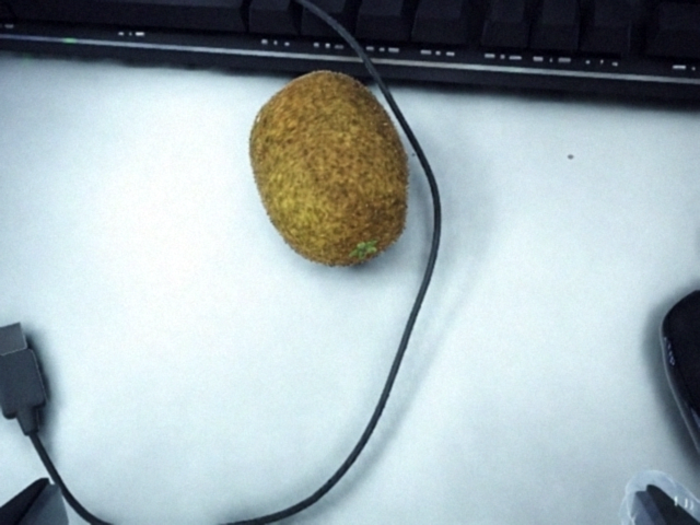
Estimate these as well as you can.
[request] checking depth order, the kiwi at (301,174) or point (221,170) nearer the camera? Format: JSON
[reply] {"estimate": "kiwi at (301,174)"}
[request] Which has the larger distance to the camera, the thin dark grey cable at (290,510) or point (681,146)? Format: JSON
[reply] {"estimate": "point (681,146)"}
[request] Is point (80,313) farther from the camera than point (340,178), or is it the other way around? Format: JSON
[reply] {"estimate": "point (80,313)"}
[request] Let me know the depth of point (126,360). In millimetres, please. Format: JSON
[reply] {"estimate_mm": 245}
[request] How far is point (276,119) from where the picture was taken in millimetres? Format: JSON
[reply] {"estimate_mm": 225}
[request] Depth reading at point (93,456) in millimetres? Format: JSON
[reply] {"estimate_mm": 230}
